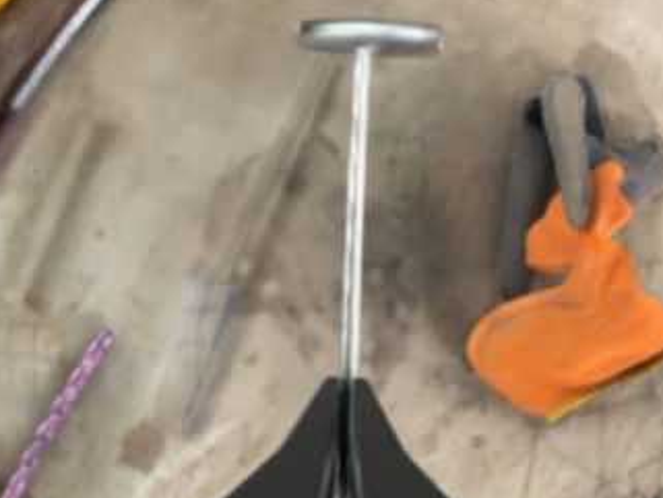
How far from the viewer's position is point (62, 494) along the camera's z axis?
7.79 inches

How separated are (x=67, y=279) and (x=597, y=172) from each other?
242 mm

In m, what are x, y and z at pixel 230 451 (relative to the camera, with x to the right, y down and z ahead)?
(-0.048, 0.092, 0.210)

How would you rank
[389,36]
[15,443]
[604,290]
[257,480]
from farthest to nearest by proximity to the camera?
[15,443], [604,290], [389,36], [257,480]

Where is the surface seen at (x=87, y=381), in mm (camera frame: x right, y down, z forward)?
(-117, 62, 210)

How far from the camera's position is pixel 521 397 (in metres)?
0.211

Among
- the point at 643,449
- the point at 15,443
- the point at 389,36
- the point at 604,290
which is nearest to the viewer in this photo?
the point at 389,36

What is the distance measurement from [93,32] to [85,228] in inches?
4.59

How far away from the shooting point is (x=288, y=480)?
2.50 inches

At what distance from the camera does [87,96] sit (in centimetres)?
23.7

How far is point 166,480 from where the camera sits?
20.4 centimetres

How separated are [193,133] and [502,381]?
0.191 m

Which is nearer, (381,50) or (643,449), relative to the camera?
(381,50)

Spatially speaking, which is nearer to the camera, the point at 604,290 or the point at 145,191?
the point at 604,290

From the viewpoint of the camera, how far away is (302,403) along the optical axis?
8.51 inches

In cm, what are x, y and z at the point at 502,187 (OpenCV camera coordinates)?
(8.8, -3.2, 24.3)

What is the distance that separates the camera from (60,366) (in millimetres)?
210

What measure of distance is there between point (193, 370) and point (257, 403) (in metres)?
0.033

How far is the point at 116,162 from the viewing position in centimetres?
23.1

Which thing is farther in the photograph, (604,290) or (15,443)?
(15,443)

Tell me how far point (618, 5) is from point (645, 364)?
0.832 feet

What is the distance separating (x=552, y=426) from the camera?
221mm

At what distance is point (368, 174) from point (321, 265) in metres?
0.051
